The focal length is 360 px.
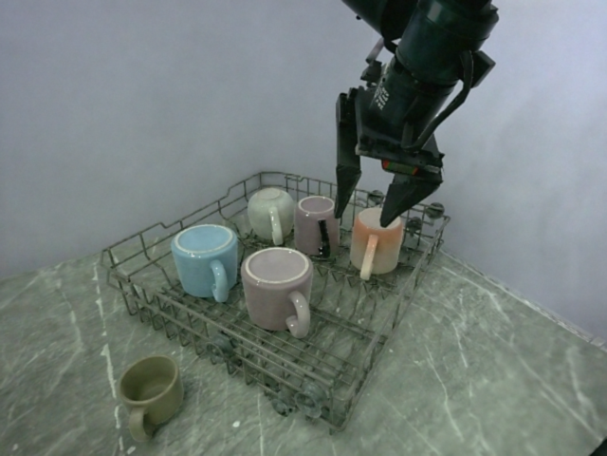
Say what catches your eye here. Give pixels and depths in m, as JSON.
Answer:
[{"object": "peach cup", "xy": [377, 253], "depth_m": 0.607}, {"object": "mauve cup", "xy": [272, 288], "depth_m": 0.472}, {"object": "cream white mug", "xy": [279, 212], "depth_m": 0.700}, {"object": "purple cup", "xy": [314, 230], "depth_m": 0.657}, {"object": "light blue mug", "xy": [196, 269], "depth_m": 0.544}, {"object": "grey wire dish rack", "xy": [312, 405], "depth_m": 0.344}]

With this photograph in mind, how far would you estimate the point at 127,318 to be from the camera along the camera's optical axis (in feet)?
1.844

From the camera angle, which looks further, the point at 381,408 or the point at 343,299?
the point at 343,299

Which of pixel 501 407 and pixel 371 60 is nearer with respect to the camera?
pixel 371 60

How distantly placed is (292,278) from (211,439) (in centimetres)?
20.6

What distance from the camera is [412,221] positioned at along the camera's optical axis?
0.719m

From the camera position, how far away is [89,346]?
51.5 cm

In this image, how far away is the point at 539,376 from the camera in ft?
1.515

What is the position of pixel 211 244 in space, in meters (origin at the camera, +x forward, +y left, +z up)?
(0.565, 0.146, -0.026)

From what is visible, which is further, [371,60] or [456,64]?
[371,60]

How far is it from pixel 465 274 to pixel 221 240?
0.436 m

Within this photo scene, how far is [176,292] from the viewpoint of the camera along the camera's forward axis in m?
0.616

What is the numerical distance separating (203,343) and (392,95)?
1.360 ft

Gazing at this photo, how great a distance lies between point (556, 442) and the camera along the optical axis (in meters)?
0.390

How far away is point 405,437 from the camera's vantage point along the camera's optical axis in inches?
15.61

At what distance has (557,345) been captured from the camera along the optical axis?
1.659ft

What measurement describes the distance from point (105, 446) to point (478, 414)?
1.385ft

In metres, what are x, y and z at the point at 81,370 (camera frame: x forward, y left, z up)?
(0.479, 0.298, -0.190)
